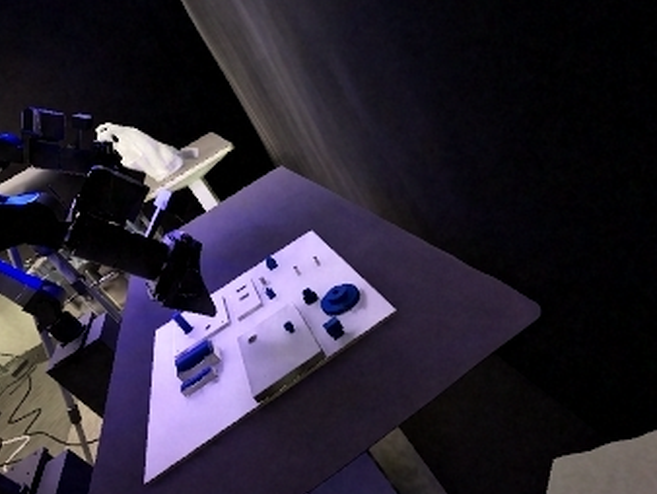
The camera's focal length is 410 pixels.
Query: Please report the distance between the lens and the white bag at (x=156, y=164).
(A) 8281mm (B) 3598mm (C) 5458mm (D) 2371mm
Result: (D)
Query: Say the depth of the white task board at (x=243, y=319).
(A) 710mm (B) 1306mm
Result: (A)
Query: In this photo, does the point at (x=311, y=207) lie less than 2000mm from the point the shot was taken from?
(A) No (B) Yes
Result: (B)
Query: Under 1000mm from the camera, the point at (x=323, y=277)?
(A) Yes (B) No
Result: (A)
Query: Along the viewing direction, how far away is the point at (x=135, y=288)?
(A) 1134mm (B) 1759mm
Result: (A)
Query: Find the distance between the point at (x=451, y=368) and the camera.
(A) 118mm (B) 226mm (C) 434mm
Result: (C)
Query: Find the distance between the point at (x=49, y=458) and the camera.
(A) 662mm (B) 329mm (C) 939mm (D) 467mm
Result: (A)
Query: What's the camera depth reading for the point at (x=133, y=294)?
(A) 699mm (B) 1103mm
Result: (B)
